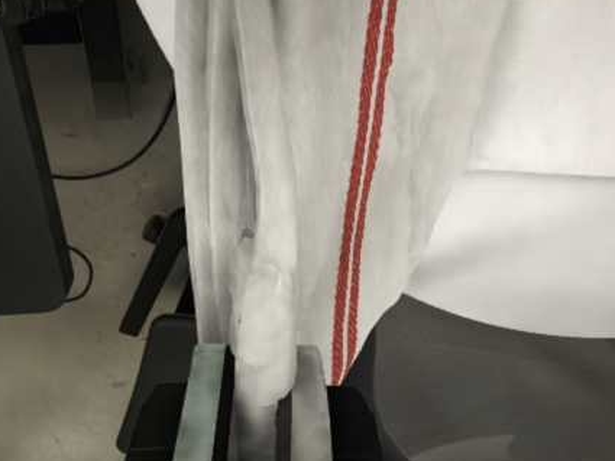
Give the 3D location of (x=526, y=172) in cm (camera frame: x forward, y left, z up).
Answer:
(41.9, -16.1, 4.3)

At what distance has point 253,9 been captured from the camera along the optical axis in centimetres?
7.6

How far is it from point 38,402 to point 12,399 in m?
0.064

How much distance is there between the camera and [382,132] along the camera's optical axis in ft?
0.531

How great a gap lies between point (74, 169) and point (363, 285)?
106.1cm

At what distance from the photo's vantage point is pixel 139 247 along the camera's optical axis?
1.222 metres

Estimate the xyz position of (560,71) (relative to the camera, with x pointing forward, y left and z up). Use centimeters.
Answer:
(37.9, -16.7, 10.5)

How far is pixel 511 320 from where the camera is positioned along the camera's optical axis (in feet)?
1.598

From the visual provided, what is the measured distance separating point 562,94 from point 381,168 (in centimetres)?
27.4

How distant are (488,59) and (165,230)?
56.1cm

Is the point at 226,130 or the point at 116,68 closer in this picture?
the point at 226,130

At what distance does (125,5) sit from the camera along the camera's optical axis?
0.991 meters

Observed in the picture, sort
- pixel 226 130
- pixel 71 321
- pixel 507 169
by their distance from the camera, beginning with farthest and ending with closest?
1. pixel 71 321
2. pixel 507 169
3. pixel 226 130

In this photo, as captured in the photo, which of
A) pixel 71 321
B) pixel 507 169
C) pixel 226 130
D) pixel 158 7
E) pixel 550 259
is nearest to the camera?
pixel 226 130

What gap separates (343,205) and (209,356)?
7.8cm

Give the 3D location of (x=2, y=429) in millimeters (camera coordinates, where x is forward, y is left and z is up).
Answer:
(1413, 818, -534)

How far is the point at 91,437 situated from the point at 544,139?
1.461 m

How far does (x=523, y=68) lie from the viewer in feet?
1.228

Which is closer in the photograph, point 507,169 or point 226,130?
point 226,130

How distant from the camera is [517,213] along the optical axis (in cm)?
43.5

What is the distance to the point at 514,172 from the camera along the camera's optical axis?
0.418 m

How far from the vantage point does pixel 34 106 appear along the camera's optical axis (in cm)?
33.5

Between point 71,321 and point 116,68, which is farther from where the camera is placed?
point 71,321
